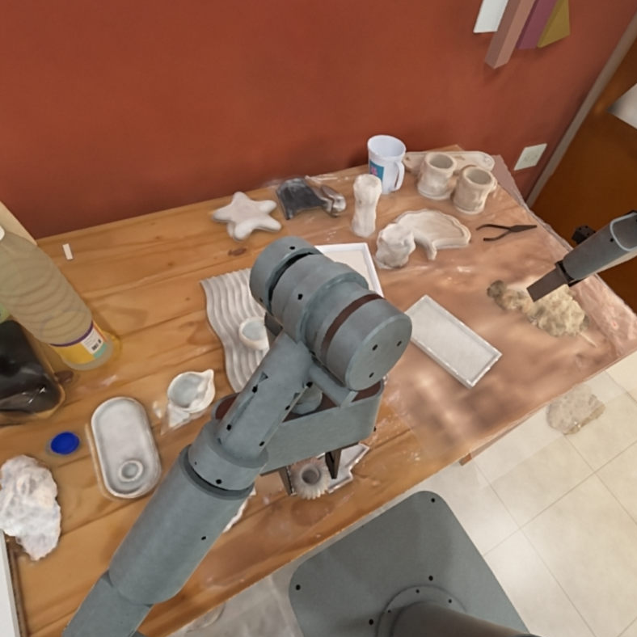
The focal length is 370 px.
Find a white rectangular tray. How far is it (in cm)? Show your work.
Pixel: (453, 350)
Endpoints: (409, 308), (486, 371)
Span in pixels = √((486 − 409)² + (371 − 308)²) = 99 px
Physical span ≈ 18.9 cm
Depth = focal length × physical span ÷ span in pixels = 370 × 18.9 ÷ 99 = 70.6 cm
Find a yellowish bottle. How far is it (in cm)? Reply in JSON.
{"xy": [16, 288], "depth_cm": 42.3}
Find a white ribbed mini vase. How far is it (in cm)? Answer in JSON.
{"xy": [314, 474], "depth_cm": 49.6}
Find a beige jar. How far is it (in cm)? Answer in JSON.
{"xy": [475, 191], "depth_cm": 85.7}
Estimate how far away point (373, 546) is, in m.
0.995
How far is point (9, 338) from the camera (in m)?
0.531
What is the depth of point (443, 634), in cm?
64.5
